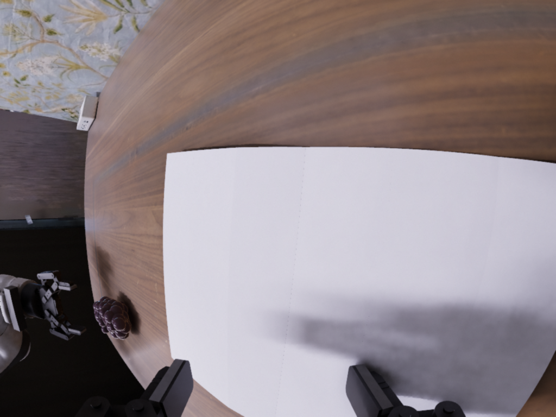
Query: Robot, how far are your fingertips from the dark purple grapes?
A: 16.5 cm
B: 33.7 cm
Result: B: 33.7 cm
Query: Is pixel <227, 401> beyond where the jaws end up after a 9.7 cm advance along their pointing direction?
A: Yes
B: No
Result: B: No
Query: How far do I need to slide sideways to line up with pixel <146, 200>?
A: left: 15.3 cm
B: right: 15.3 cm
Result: A: left: 15.3 cm
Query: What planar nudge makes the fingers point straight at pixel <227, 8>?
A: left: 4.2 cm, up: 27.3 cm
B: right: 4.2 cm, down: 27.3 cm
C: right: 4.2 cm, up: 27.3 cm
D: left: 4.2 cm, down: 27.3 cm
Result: A: left: 4.2 cm, up: 27.3 cm
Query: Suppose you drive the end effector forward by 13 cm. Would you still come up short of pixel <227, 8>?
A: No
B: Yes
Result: A: No
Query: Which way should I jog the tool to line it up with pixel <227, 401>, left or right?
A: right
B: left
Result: B: left
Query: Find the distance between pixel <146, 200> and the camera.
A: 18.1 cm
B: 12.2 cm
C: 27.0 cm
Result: C: 27.0 cm
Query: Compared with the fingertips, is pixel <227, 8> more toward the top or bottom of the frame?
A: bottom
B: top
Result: B: top
